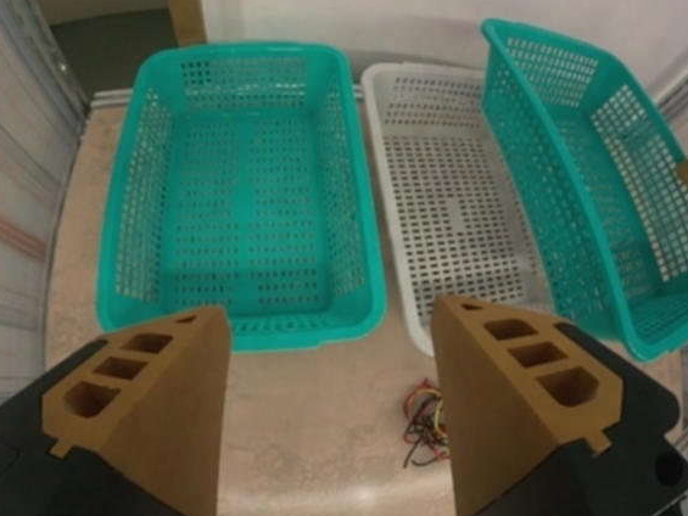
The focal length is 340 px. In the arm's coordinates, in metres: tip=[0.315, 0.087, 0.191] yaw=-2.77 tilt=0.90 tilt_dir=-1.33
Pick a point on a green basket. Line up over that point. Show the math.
Green basket: at (669, 321)
Where the gripper would land: (300, 338)
Gap right in the picture ≈ 0.291 m
Gap up in the picture ≈ -0.035 m, after correcting for the viewing angle (in raw pixels, the point is above the landing spot)
Picture right, in the arm's axes = (cos(yaw), sin(yaw)) = (cos(-2.77), sin(-2.77)) = (-0.932, -0.363)
Picture up, in the arm's axes = (-sin(yaw), cos(yaw)) = (0.363, -0.932)
Move = gap right × picture right + gap up × picture up = 0.291 × (-0.932, -0.363) + (-0.035) × (0.363, -0.932) = (-0.284, -0.073) m
Target = tip + move = (0.315, 0.087) + (-0.284, -0.073) = (0.031, 0.014) m
Length of the move = √((-0.284)² + (-0.073)²) = 0.293 m
Lined up before moving (within 0.02 m)? 0.293 ≥ 0.02, so no
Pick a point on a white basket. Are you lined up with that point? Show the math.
White basket: at (380, 79)
Where the gripper would land: (300, 338)
Gap right in the picture ≈ 0.100 m
Gap up in the picture ≈ 0.303 m
Picture right, in the arm's axes = (cos(yaw), sin(yaw)) = (cos(-2.77), sin(-2.77)) = (-0.932, -0.363)
Picture up, in the arm's axes = (-sin(yaw), cos(yaw)) = (0.363, -0.932)
Move = gap right × picture right + gap up × picture up = 0.100 × (-0.932, -0.363) + 0.303 × (0.363, -0.932) = (0.017, -0.319) m
Target = tip + move = (0.315, 0.087) + (0.017, -0.319) = (0.332, -0.232) m
Length of the move = √(0.017² + (-0.319)²) = 0.319 m
Lined up (within 0.02 m)? 0.319 ≥ 0.02, so no
